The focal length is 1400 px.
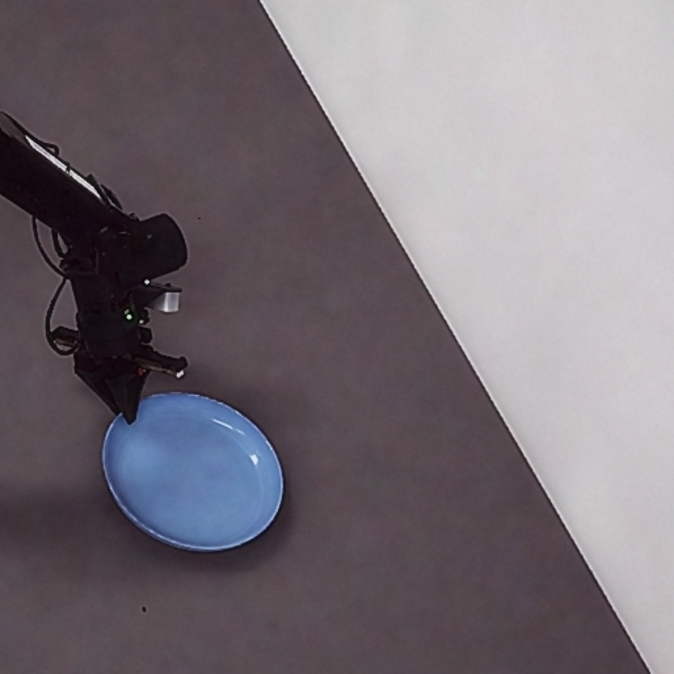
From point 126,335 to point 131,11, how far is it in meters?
0.794

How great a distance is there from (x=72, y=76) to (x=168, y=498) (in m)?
0.710

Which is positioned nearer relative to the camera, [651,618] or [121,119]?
[651,618]

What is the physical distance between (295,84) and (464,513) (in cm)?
75.7

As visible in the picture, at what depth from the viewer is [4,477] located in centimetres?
142.6

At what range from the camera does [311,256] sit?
71.05 inches

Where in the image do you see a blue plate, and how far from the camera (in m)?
[189,462], 1.500 m

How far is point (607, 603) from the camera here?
1.571 m

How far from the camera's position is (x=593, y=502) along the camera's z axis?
158.9 cm

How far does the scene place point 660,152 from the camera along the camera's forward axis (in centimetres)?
144.0

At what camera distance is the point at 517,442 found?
5.586 feet

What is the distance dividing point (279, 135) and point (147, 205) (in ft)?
0.883

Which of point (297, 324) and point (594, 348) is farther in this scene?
point (297, 324)

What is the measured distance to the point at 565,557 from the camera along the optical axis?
1597 mm

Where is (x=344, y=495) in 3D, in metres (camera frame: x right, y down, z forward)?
(0.008, 0.174, 1.555)

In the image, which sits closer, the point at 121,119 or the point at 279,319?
the point at 279,319

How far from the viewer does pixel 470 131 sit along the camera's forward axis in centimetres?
172.5

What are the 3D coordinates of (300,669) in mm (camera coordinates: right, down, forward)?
(-36, 327, 1388)
